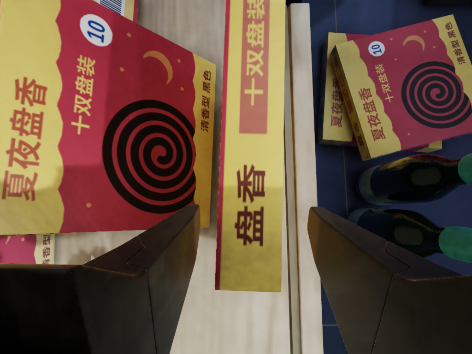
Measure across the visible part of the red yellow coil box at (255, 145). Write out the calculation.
Real size: about 2.3 cm
Edge pixels: (220, 145), (283, 146)
Size in pixels = sqrt((283 - 220)^2 + (146 - 145)^2) = 63 px
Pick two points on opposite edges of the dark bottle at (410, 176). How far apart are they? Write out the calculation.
Real size: about 4.1 cm
Edge pixels: (407, 156), (415, 203)
Size in pixels = sqrt((415 - 407)^2 + (203 - 156)^2) = 48 px
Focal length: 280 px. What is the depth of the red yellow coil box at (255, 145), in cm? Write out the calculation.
Depth = focal length * real size / size in pixels = 280 * 2.3 / 63 = 10.2 cm
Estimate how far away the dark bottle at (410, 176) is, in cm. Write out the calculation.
Depth = focal length * real size / size in pixels = 280 * 4.1 / 48 = 23.9 cm
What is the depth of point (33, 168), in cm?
13.7
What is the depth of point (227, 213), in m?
0.10
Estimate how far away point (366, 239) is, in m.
0.08
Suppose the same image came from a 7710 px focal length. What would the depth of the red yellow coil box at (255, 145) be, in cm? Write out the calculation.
Depth = focal length * real size / size in pixels = 7710 * 2.3 / 63 = 281.5 cm
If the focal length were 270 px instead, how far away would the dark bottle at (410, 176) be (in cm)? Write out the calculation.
Depth = focal length * real size / size in pixels = 270 * 4.1 / 48 = 23.1 cm
